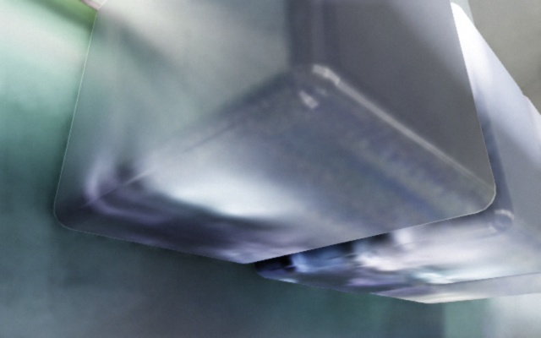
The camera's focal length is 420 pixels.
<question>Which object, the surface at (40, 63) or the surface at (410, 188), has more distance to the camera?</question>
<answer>surface at (40, 63)</answer>
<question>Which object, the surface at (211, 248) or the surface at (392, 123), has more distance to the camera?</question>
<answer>surface at (211, 248)</answer>
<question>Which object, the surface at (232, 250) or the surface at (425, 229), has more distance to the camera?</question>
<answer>surface at (232, 250)</answer>
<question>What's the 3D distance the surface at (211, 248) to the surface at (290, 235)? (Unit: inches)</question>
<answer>2.2</answer>
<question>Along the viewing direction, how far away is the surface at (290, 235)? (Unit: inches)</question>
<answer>9.5</answer>
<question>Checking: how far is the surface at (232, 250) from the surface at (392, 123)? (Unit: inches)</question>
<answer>6.5</answer>
